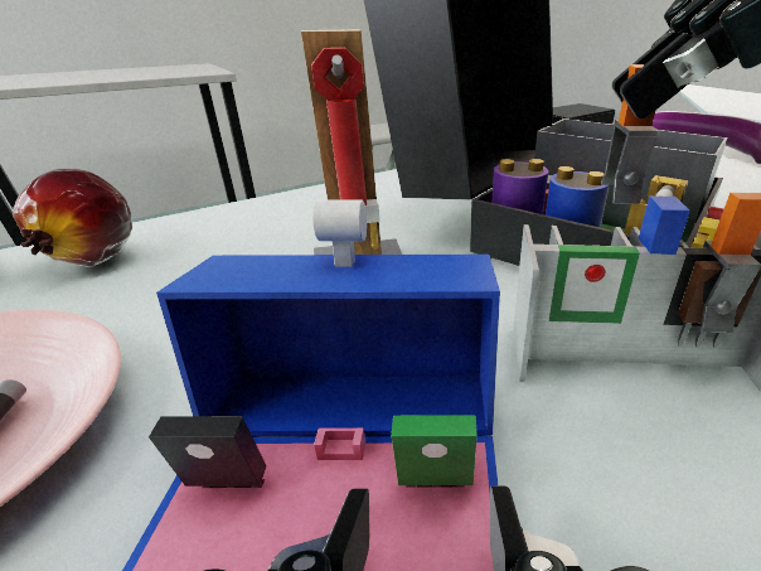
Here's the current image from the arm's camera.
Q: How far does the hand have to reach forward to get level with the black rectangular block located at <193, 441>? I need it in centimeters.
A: Along the gripper's pointing direction, the black rectangular block located at <193, 441> lies ahead of the fingertips by 0.9 centimeters.
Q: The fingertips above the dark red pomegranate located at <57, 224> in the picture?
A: No.
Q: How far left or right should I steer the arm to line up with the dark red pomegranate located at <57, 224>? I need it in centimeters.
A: To line the gripper up with the dark red pomegranate located at <57, 224>, it needs to move 28.9 centimeters left.
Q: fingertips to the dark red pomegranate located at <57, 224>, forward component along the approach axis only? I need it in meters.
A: Moving straight along its axis, the tool tip reaches the level of the dark red pomegranate located at <57, 224> after 0.200 meters.
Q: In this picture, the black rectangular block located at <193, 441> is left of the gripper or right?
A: In the photo, the black rectangular block located at <193, 441> is found to the left of the gripper.
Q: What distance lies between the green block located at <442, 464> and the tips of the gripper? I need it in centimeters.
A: The Euclidean distance from the gripper fingertips to the green block located at <442, 464> is 2.0 centimeters.
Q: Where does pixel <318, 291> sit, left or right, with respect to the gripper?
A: The side of the gripper that pixel <318, 291> is on is the left.
